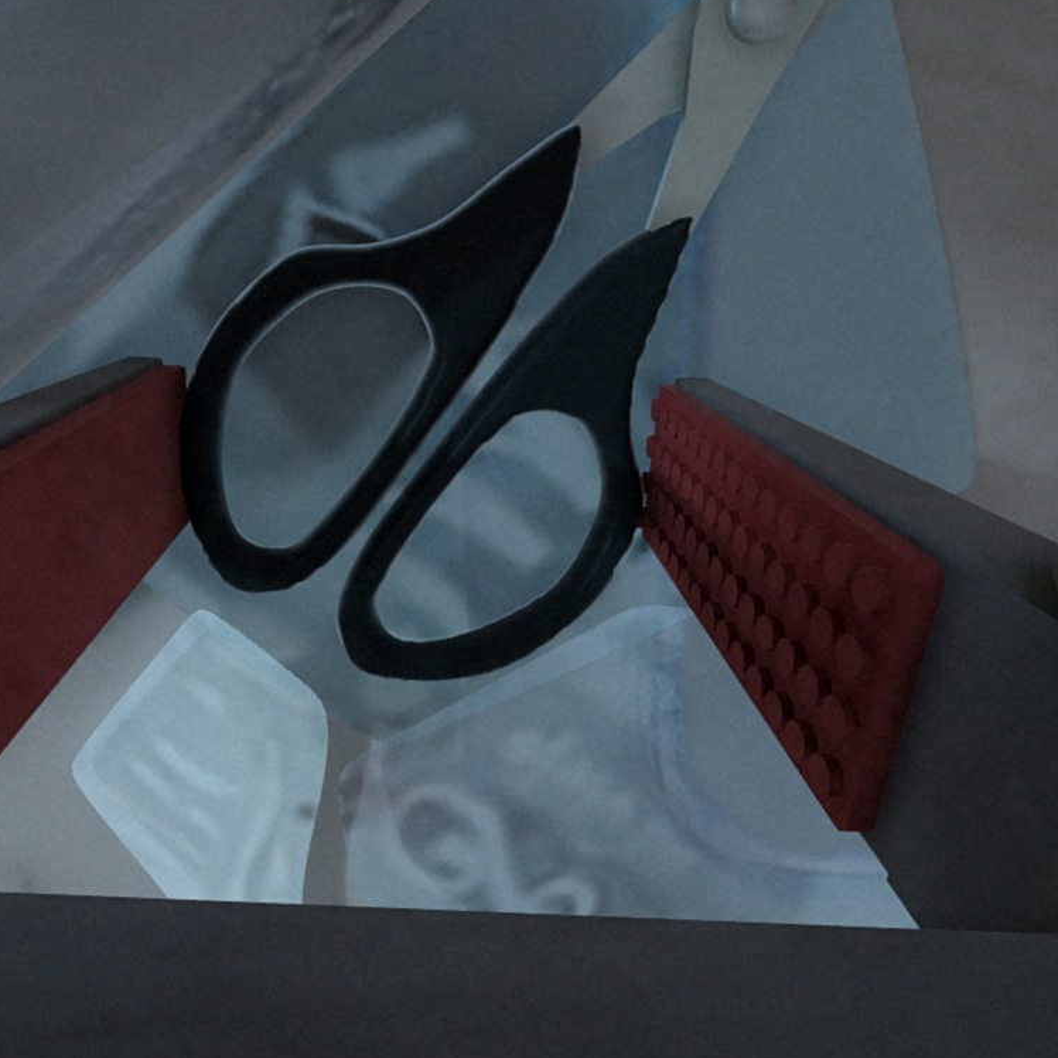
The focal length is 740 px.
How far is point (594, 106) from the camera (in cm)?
9.0
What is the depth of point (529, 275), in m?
0.092
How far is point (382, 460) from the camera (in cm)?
9.7
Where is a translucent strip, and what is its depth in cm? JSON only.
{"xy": [205, 806], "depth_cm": 11.5}
